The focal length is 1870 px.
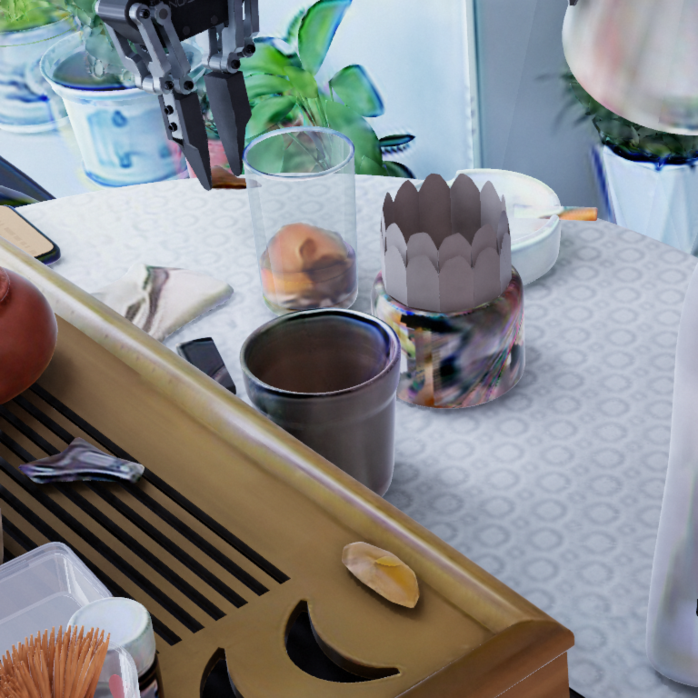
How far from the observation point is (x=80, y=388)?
833 millimetres

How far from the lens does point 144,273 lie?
1022 millimetres

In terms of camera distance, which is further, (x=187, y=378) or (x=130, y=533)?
(x=187, y=378)

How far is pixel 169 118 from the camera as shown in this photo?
3.385 ft

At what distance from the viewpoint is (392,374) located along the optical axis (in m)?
0.817

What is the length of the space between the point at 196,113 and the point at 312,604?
40.2 cm

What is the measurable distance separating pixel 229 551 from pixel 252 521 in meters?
0.020

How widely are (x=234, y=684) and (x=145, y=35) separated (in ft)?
1.412

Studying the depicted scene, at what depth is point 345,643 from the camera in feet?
2.237

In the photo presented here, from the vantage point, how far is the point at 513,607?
68.2cm

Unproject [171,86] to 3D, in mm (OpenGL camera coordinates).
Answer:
(-96, 141, -1007)

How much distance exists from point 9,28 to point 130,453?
1.946 metres

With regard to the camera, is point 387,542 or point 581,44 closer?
point 581,44

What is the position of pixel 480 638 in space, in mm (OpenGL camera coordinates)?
(48, -105, -679)

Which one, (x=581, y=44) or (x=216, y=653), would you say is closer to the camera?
(x=581, y=44)

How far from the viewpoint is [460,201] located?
0.920m

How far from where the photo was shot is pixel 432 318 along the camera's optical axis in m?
0.885
